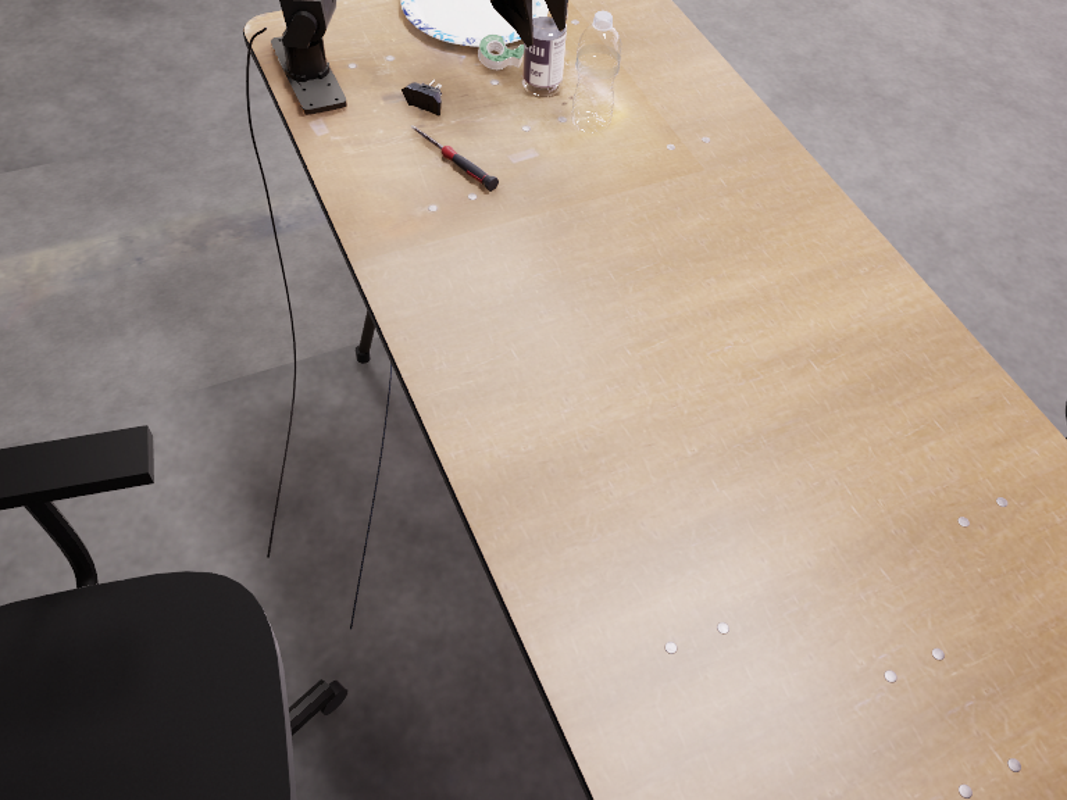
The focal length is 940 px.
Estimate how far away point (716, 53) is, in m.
1.64
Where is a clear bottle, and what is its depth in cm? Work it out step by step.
Pixel: (592, 96)
Edges: (590, 132), (601, 29)
Apparent size = sqrt((601 - 590)^2 + (132 - 29)^2) = 104 px
Physical size: about 16.5 cm
Distance = focal length * physical size / apparent size = 940 * 16.5 / 104 = 149.1 cm
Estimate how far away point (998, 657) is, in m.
1.01
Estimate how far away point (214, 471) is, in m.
1.91
